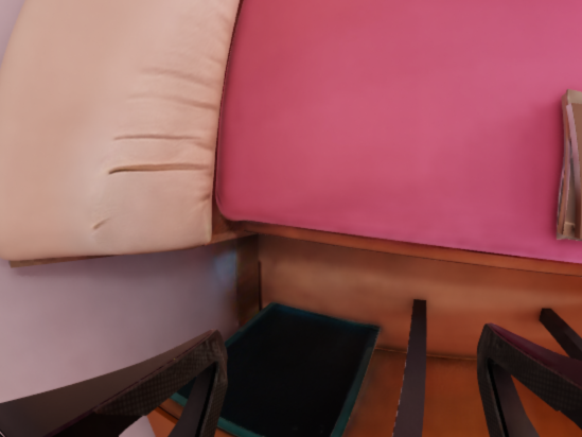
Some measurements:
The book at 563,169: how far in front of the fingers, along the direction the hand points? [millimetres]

Close to 259 mm.

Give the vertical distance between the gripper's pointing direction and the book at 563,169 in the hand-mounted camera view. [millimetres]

Jog 42 mm up.

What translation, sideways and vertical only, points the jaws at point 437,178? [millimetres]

130 mm to the right and 3 mm up should do it.

